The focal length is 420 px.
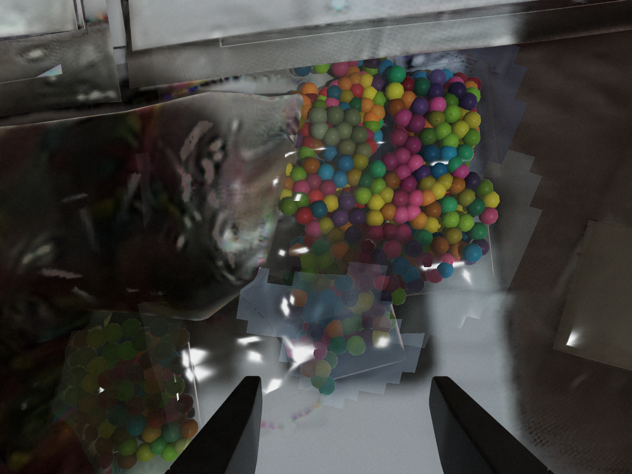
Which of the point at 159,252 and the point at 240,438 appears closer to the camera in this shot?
the point at 240,438

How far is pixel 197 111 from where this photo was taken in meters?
0.148

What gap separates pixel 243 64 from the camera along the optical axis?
15.6cm

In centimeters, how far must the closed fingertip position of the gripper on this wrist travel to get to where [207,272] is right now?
6.6

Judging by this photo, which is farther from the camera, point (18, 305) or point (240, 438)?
point (18, 305)

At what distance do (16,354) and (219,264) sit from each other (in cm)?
8.1

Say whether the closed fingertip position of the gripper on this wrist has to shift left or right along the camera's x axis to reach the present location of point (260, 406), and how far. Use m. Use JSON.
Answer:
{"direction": "left", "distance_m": 0.023}

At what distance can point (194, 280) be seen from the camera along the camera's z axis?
0.493 feet

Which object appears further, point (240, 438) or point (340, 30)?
point (340, 30)

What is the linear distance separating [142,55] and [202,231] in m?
0.071

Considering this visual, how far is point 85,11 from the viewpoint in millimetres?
156

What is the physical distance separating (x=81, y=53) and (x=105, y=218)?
0.204 feet

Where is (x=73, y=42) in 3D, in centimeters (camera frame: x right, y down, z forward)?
(-9.0, -7.2, 15.5)

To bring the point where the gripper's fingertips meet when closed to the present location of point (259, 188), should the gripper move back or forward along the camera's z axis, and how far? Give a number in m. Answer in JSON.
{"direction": "forward", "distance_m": 0.038}

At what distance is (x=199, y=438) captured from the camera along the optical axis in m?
0.087

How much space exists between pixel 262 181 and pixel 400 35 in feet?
0.245

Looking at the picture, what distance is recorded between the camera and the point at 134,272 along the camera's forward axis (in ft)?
0.500

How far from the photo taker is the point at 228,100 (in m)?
0.153

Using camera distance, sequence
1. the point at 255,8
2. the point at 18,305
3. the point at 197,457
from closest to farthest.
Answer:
the point at 197,457 → the point at 255,8 → the point at 18,305

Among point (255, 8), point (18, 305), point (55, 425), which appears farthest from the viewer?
point (55, 425)

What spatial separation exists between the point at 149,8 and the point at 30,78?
74 mm

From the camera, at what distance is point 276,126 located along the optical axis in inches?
6.00

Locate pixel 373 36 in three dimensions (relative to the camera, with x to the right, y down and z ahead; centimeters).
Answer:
(2.1, -7.4, 15.6)

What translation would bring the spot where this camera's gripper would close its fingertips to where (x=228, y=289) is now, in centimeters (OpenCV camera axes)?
(-4.1, -2.2, 4.4)

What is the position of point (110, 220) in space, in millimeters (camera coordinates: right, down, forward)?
(-76, -6, 155)

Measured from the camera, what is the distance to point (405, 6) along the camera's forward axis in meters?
0.112

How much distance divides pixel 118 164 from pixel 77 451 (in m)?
0.114
